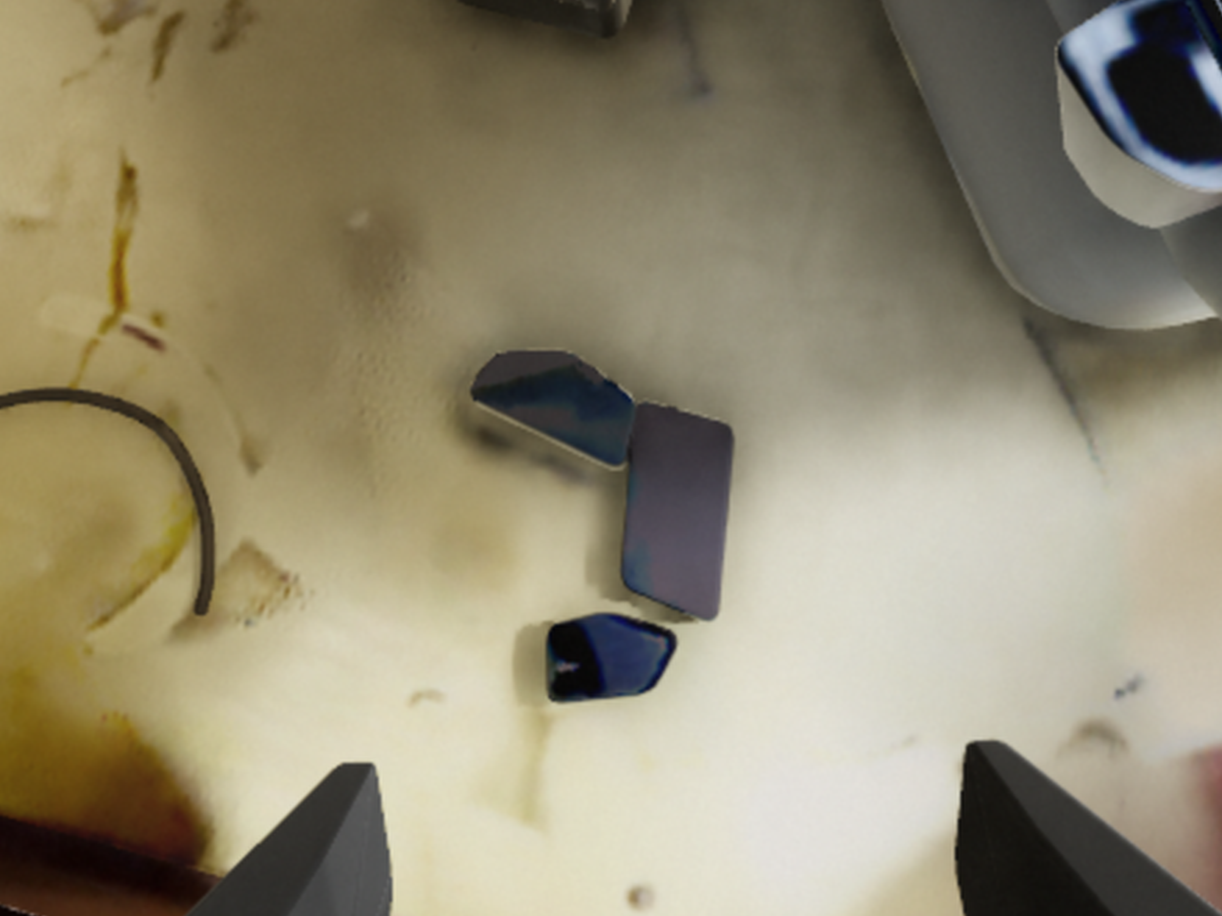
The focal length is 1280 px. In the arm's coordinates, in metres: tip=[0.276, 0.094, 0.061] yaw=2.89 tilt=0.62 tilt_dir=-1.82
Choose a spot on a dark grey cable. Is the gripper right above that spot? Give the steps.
Dark grey cable: pixel (26, 399)
Going straight down, the gripper lands at: (656, 688)
Gap right in the image ≈ -0.115 m
Gap up in the image ≈ 0.056 m
Image right, in the arm's axes = (cos(yaw), sin(yaw)) = (cos(2.89), sin(2.89)) = (-0.969, 0.249)
Image up, in the arm's axes = (-sin(yaw), cos(yaw)) = (-0.249, -0.969)
Move = gap right × image right + gap up × image up = -0.115 × (-0.969, 0.249) + 0.056 × (-0.249, -0.969) = (0.097, -0.083) m
Target = tip + move = (0.276, 0.094) + (0.097, -0.083) = (0.373, 0.011) m
Length of the move = √(0.097² + (-0.083)²) = 0.128 m
Lined up (within 0.02 m)? 0.128 ≥ 0.02, so no
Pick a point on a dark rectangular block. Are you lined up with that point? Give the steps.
Dark rectangular block: pixel (686, 458)
Going straight down, the gripper lands at: (656, 688)
Gap right in the image ≈ 0.007 m
Gap up in the image ≈ 0.040 m
Image right, in the arm's axes = (cos(yaw), sin(yaw)) = (cos(2.89), sin(2.89)) = (-0.969, 0.249)
Image up, in the arm's axes = (-sin(yaw), cos(yaw)) = (-0.249, -0.969)
Move = gap right × image right + gap up × image up = 0.007 × (-0.969, 0.249) + 0.040 × (-0.249, -0.969) = (-0.017, -0.037) m
Target = tip + move = (0.276, 0.094) + (-0.017, -0.037) = (0.259, 0.057) m
Length of the move = √((-0.017)² + (-0.037)²) = 0.041 m
Lined up (within 0.02 m)? 0.041 ≥ 0.02, so no
